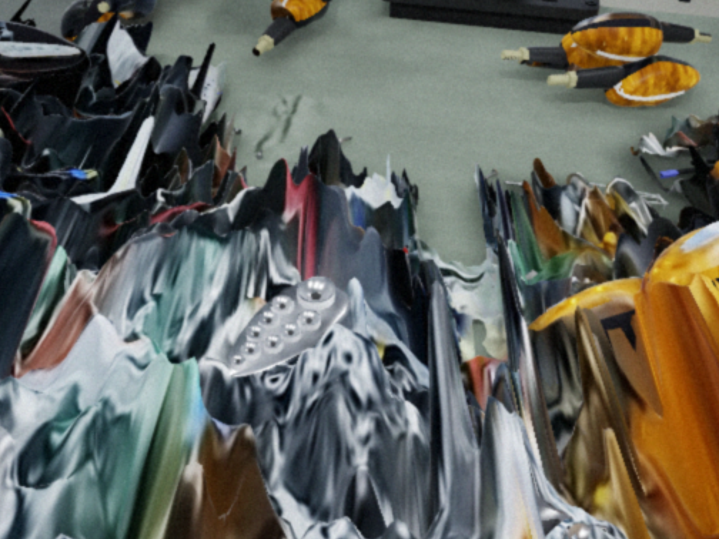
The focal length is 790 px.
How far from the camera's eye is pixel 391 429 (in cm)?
31.9

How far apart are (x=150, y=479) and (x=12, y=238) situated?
0.118 m

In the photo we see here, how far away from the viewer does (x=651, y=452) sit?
332mm

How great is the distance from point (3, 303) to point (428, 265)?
210 mm

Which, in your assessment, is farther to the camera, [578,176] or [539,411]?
[578,176]

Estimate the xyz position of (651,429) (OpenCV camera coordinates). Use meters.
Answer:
(0.126, 0.069, 0.339)

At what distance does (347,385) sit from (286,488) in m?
0.048

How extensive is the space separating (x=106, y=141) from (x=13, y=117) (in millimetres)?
58

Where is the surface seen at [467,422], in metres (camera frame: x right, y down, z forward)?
(0.041, 0.058, 0.301)

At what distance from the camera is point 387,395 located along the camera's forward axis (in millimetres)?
331

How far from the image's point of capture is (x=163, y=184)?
48.2 centimetres

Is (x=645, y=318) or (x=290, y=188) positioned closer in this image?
(x=645, y=318)

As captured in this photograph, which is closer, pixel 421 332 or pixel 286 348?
pixel 286 348

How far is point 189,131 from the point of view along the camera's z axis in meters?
0.523

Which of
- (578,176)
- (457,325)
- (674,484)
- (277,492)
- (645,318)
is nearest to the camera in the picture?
(277,492)

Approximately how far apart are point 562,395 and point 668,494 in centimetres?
5.9

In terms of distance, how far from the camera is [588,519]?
0.302 meters

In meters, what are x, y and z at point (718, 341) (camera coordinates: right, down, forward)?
(0.151, 0.030, 0.330)

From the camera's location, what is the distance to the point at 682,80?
0.595 meters

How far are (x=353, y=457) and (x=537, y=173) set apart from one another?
258 mm

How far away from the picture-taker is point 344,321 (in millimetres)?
375

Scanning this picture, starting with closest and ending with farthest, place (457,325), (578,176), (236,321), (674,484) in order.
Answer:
(674,484) < (236,321) < (457,325) < (578,176)

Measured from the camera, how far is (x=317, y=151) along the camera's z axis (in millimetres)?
482
